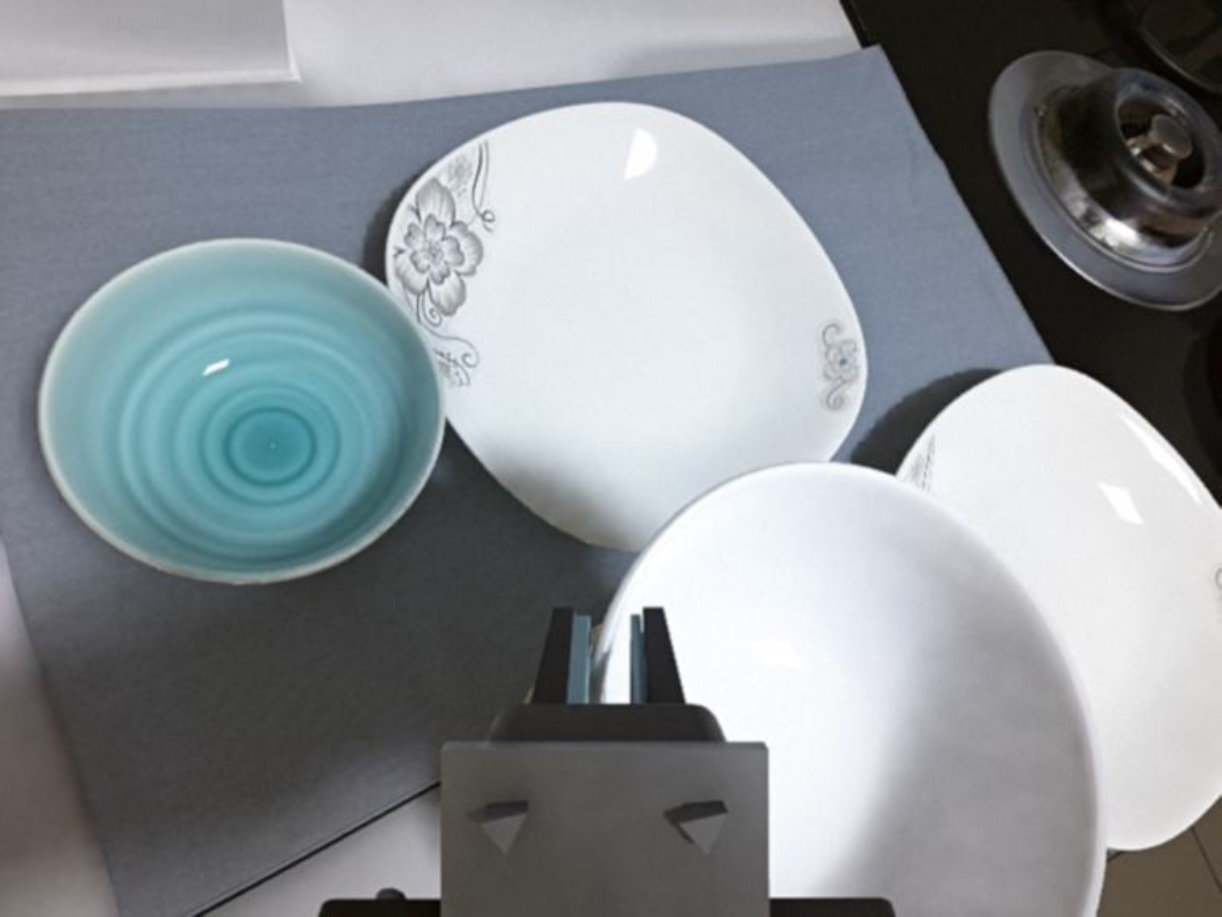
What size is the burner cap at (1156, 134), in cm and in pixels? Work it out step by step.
Physical size: about 3.4 cm
Edges: (1142, 121), (1180, 158)
Apparent size = sqrt((1180 - 1142)^2 + (158 - 121)^2) = 53 px
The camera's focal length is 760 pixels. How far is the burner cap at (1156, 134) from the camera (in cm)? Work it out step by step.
Depth = focal length * physical size / apparent size = 760 * 3.4 / 53 = 48.8 cm
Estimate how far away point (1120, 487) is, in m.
0.407
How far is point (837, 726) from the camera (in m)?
0.208
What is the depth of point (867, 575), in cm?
20.3
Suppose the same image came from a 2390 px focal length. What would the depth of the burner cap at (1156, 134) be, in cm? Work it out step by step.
Depth = focal length * physical size / apparent size = 2390 * 3.4 / 53 = 153.3 cm
